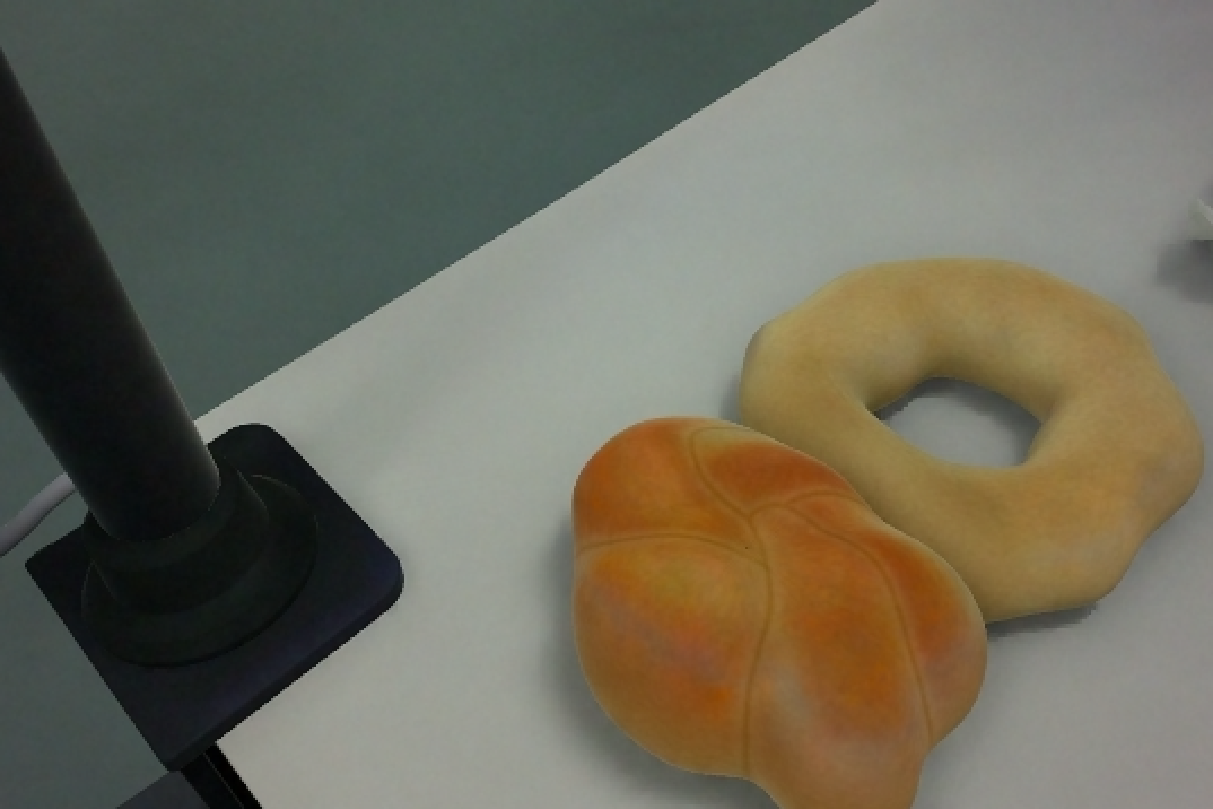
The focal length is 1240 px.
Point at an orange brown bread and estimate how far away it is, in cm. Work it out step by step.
Pixel: (708, 525)
Edges: (571, 526), (961, 721)
Size in the image = √((961 - 571)² + (721 - 526)²) = 436 px
True size ≈ 8.8 cm
Distance from the camera = focal length × true size / size in the image = 1240 × 8.8 / 436 = 25.0 cm
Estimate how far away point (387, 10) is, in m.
1.966
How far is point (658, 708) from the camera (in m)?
0.241
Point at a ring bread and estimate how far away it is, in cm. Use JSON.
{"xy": [1042, 527], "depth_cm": 26.4}
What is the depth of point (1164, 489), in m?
0.273
